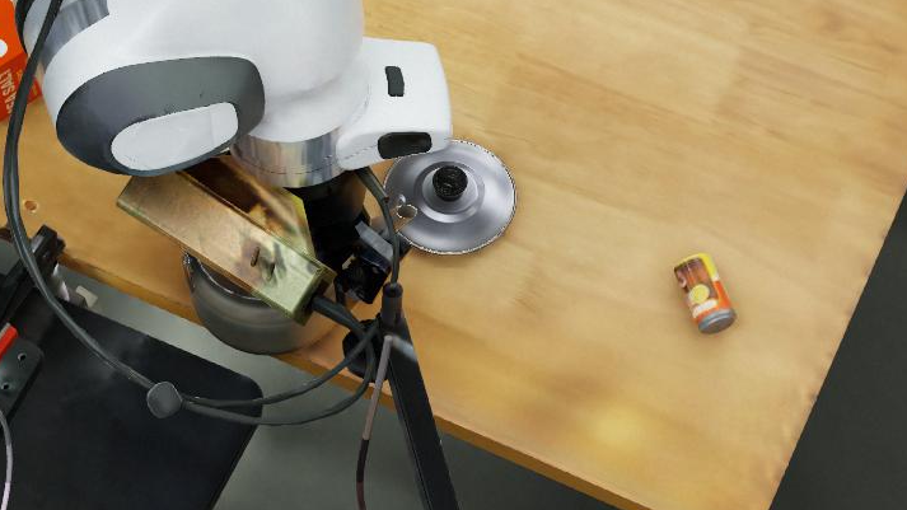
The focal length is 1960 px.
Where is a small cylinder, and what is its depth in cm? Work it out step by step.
Pixel: (707, 288)
Edges: (688, 256), (721, 330)
Size in the image = sqrt((721 - 688)^2 + (330 - 256)^2) = 81 px
Physical size ≈ 5.5 cm
Distance from the camera = focal length * physical size / size in the image = 1960 * 5.5 / 81 = 133.1 cm
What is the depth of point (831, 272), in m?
1.361
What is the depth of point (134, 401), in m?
1.334
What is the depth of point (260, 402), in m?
1.033
